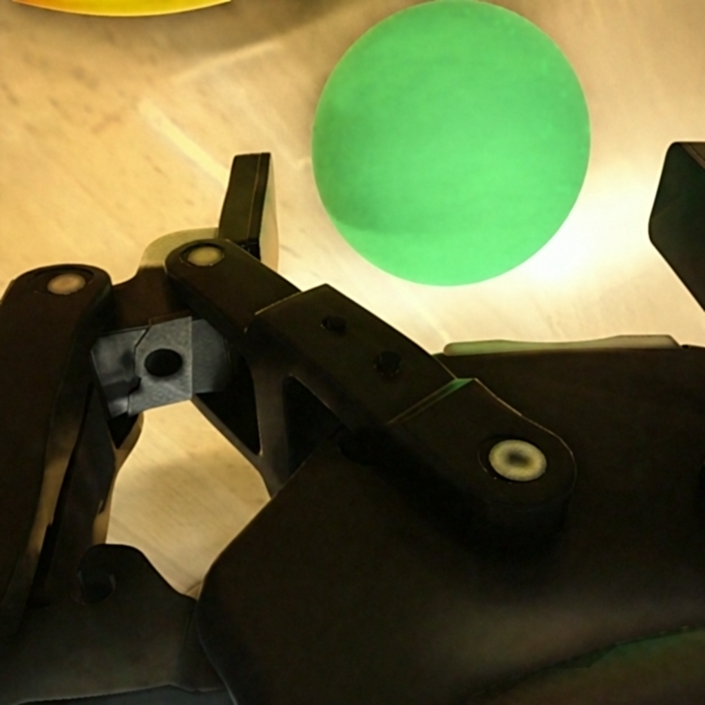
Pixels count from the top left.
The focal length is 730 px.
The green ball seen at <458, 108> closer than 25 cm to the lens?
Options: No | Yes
Yes
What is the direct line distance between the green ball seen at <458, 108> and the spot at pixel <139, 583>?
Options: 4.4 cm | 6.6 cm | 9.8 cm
9.8 cm
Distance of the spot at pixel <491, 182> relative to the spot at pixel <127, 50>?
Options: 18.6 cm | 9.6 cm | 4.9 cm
9.6 cm
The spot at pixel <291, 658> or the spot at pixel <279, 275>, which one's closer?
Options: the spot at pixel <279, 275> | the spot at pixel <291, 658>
the spot at pixel <291, 658>
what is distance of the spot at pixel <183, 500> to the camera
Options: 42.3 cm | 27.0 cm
27.0 cm
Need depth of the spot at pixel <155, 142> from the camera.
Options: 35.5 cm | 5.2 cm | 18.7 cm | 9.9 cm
18.7 cm
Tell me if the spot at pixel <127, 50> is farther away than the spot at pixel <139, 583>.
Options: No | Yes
Yes
